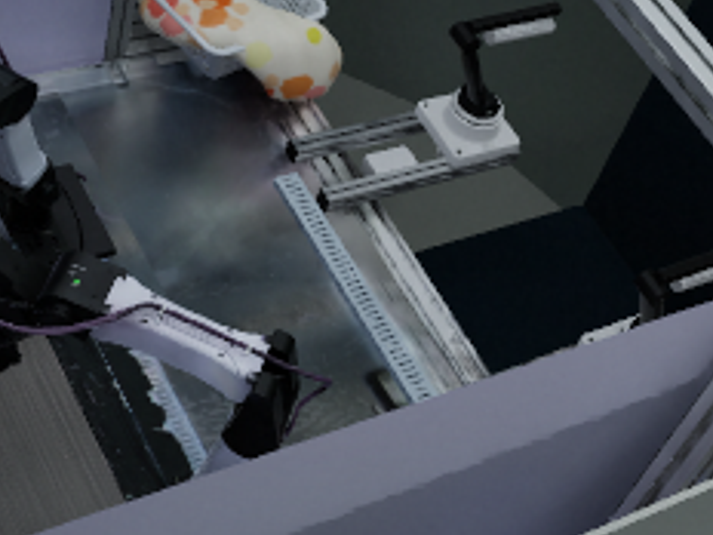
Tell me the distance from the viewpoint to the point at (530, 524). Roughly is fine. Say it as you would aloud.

five feet

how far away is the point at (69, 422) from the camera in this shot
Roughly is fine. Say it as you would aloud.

seven feet

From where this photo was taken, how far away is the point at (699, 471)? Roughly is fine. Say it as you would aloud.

five feet

